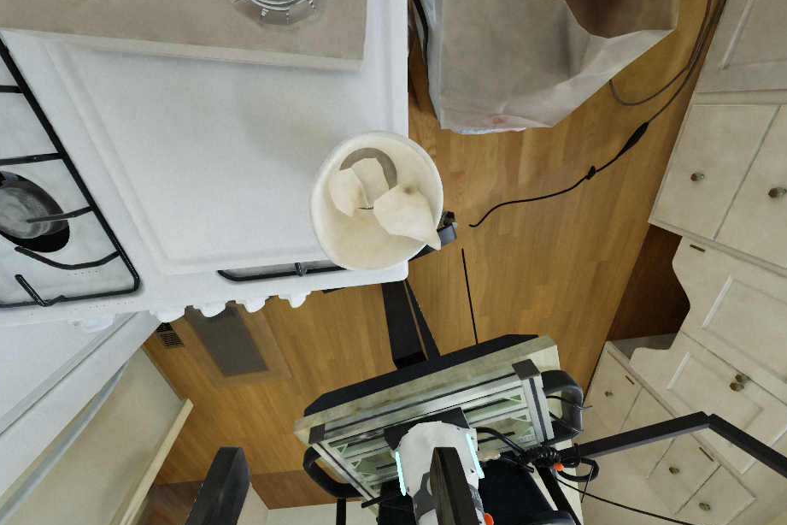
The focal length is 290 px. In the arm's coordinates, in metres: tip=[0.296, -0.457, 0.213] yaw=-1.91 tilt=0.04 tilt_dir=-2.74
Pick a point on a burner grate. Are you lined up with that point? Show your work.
Burner grate: at (19, 160)
Spot straight below the gripper: (348, 230)
Error right in the image ≈ -0.320 m
Error up in the image ≈ 0.067 m
Image right, in the arm's axes = (cos(yaw), sin(yaw)) = (cos(-1.91), sin(-1.91)) = (-0.333, -0.943)
Image up, in the arm's axes = (-sin(yaw), cos(yaw)) = (0.943, -0.333)
Move = error right × image right + error up × image up = -0.320 × (-0.333, -0.943) + 0.067 × (0.943, -0.333) = (0.170, 0.279) m
Goal = tip + move = (0.296, -0.457) + (0.170, 0.279) = (0.466, -0.178) m
Length of the move = √(0.170² + 0.279²) = 0.327 m
Lined up (within 0.02 m)? 0.327 ≥ 0.02, so no
